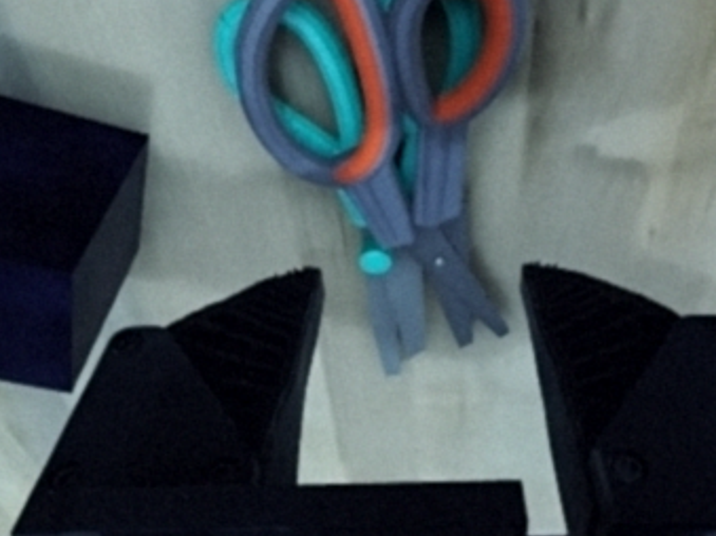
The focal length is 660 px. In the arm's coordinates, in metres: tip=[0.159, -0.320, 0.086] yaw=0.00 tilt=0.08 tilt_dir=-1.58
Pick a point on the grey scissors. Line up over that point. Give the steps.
Grey scissors: pixel (383, 197)
Spot straight below the gripper: (420, 188)
Gap right in the image ≈ -0.013 m
Gap up in the image ≈ -0.004 m
Image right, in the arm's axes = (cos(yaw), sin(yaw)) = (cos(0.00), sin(0.00)) = (1.000, 0.000)
Image up, in the arm's axes = (-sin(yaw), cos(yaw)) = (0.000, 1.000)
Move = gap right * image right + gap up * image up = -0.013 * (1.000, 0.000) + (-0.004) * (0.000, 1.000) = (-0.013, -0.004) m
New position = tip + move = (0.159, -0.320) + (-0.013, -0.004) = (0.146, -0.324) m
Distance to move = sqrt((-0.013)^2 + (-0.004)^2) = 0.014 m
Lined up before moving (within 0.02 m)? 0.014 < 0.02, so yes
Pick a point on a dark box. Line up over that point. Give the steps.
Dark box: pixel (3, 184)
Spot straight below the gripper: (420, 188)
Gap right in the image ≈ -0.126 m
Gap up in the image ≈ 0.025 m
Image right, in the arm's axes = (cos(yaw), sin(yaw)) = (cos(0.00), sin(0.00)) = (1.000, 0.000)
Image up, in the arm's axes = (-sin(yaw), cos(yaw)) = (0.000, 1.000)
Move = gap right * image right + gap up * image up = -0.126 * (1.000, 0.000) + 0.025 * (0.000, 1.000) = (-0.126, 0.025) m
New position = tip + move = (0.159, -0.320) + (-0.126, 0.025) = (0.033, -0.295) m
Distance to move = sqrt((-0.126)^2 + 0.025^2) = 0.128 m
Lined up before moving (within 0.02 m)? 0.128 >= 0.02, so no
